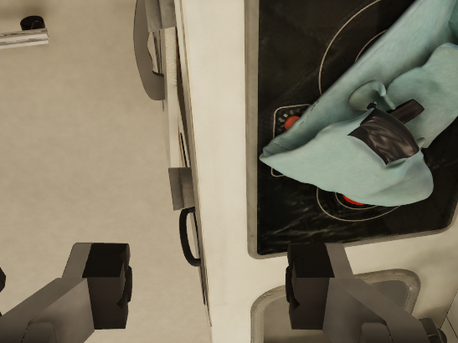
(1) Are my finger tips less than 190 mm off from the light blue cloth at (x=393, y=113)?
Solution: Nope.
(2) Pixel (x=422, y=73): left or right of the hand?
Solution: Right.
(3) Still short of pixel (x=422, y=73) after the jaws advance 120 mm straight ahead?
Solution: Yep.
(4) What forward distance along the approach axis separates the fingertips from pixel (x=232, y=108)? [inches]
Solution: Around 9.8 in.
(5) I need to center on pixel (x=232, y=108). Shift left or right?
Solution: Right.
